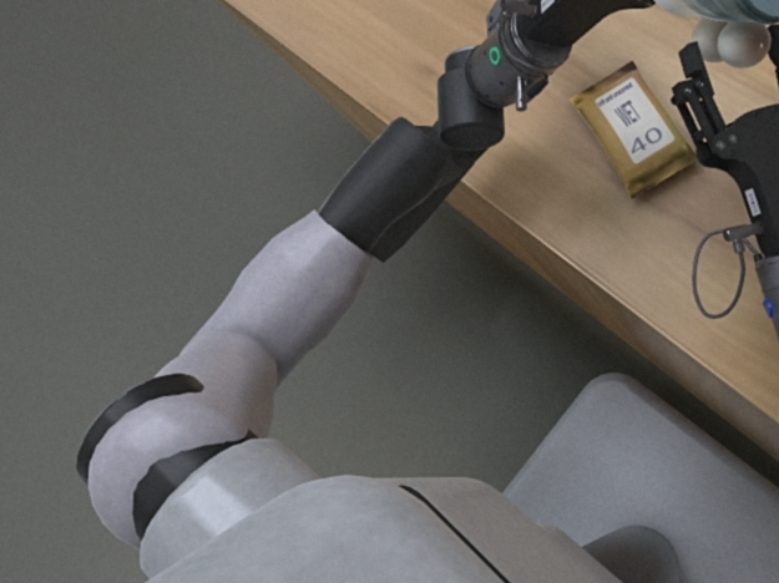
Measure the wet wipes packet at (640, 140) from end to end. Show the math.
Real size ≈ 12.7 cm
Opposite edges: (603, 79), (664, 179)
Size in the image = sqrt((664 - 603)^2 + (179 - 79)^2) = 117 px
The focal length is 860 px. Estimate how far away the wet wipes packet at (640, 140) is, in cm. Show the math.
Distance from the camera = focal length * real size / size in the image = 860 * 12.7 / 117 = 93.4 cm
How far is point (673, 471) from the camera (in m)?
1.34
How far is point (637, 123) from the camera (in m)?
0.87
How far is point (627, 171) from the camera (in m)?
0.87
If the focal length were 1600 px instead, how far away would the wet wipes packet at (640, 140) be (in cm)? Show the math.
Distance from the camera = focal length * real size / size in the image = 1600 * 12.7 / 117 = 173.7 cm
